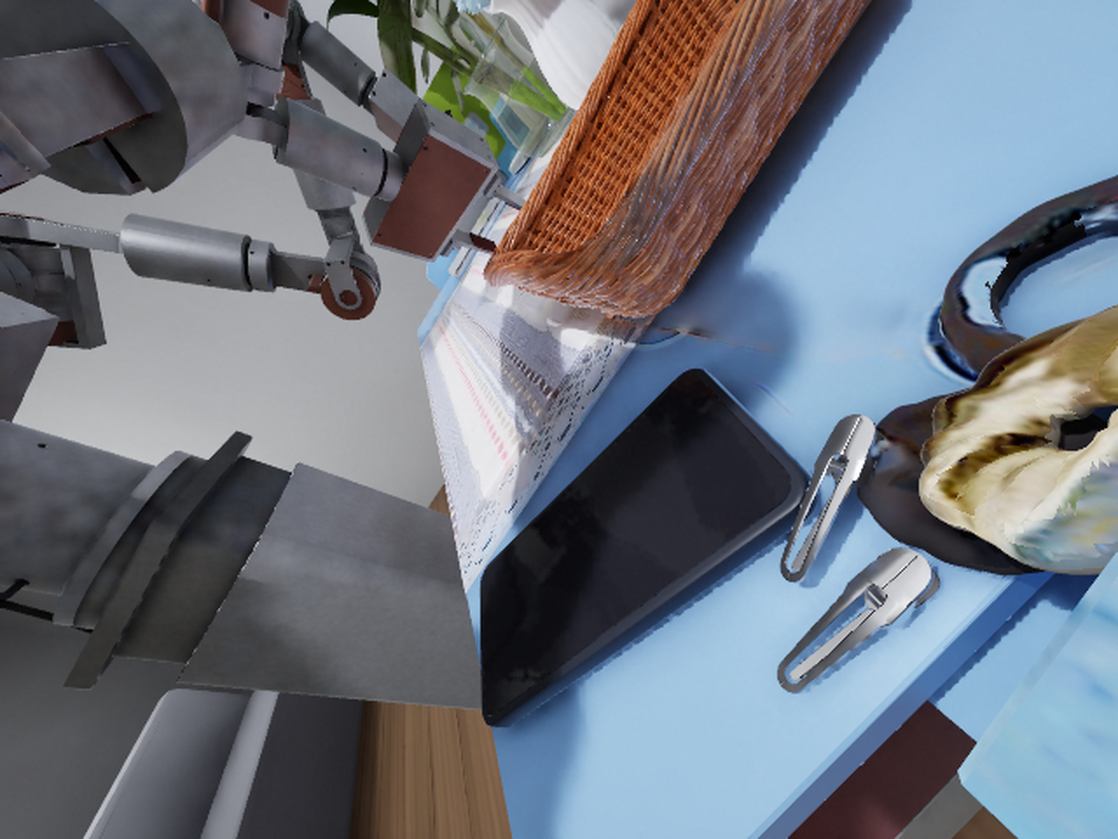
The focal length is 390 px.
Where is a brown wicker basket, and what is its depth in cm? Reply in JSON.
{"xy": [570, 242], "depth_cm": 31.2}
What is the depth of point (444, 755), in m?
1.393
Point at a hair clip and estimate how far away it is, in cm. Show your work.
Position in the image: (888, 581)
Opposite edges: (780, 685), (925, 560)
Size in the image = sqrt((925 - 780)^2 + (685 - 560)^2) = 191 px
Physical size: about 4.5 cm
Depth = focal length * physical size / size in the image = 390 * 4.5 / 191 = 9.2 cm
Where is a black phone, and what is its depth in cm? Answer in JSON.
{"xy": [640, 500], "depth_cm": 15.1}
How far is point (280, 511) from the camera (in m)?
0.320
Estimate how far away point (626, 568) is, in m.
0.141
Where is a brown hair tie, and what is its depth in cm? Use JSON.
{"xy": [975, 341], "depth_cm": 9.1}
